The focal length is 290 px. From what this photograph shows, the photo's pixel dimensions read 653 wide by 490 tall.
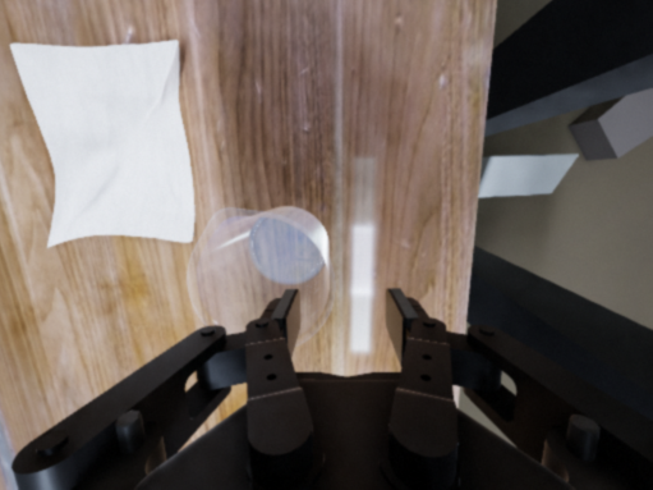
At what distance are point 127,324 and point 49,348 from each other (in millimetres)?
85

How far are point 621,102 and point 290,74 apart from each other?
1.187 meters

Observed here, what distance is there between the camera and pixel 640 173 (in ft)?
3.395

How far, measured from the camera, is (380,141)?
0.222 m

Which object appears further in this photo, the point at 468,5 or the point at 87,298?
the point at 87,298

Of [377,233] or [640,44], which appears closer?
[377,233]

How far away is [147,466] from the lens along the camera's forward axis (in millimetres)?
64

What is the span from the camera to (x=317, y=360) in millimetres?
266

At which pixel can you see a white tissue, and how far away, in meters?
(113,132), 0.222 meters

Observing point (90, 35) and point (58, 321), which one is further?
point (58, 321)

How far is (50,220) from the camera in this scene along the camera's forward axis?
24.6 centimetres

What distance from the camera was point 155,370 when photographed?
0.084m

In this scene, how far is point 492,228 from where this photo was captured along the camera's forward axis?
1.098 m

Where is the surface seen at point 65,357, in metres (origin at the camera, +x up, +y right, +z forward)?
(-0.108, -0.249, 0.276)

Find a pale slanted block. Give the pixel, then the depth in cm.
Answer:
(538,169), 75.1 cm

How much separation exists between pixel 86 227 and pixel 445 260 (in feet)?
0.999

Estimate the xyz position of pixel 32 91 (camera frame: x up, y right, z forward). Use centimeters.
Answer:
(11.8, -22.5, 22.0)

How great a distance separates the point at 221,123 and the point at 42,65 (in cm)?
13.6

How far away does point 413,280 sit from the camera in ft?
0.807
